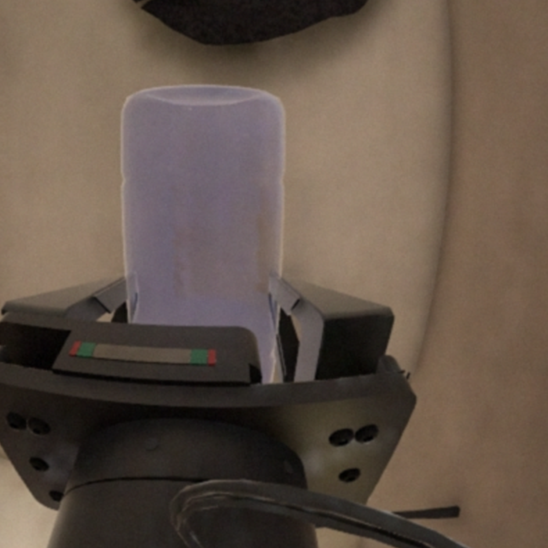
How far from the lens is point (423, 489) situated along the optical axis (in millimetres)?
180

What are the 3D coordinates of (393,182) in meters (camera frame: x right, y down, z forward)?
(0.062, -0.044, 0.187)

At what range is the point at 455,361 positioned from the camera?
172 mm

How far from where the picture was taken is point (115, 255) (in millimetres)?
202

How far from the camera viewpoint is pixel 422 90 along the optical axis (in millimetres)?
171

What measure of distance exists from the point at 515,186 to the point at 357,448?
10.7 cm

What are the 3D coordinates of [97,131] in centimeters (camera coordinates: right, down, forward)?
(-9.4, -7.3, 17.9)

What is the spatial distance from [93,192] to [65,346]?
135 mm

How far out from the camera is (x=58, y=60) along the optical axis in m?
0.17

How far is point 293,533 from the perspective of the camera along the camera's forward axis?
0.204ft

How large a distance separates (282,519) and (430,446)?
0.15 metres

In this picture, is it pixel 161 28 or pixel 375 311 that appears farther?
pixel 161 28

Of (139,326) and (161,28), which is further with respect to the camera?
(161,28)

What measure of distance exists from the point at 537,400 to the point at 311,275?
12.8 centimetres

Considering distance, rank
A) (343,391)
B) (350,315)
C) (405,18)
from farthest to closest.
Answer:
(405,18) → (350,315) → (343,391)

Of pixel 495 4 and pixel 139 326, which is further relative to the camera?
pixel 495 4

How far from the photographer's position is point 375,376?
0.08 metres

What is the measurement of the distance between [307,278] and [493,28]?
0.15m

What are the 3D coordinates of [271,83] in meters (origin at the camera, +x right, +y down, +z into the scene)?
(0.000, -0.092, 0.171)

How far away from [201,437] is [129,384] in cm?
1.9

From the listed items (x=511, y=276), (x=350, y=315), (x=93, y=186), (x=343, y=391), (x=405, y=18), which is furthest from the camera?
(x=93, y=186)

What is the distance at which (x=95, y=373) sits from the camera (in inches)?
2.96

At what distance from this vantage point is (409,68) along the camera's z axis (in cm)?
16.7
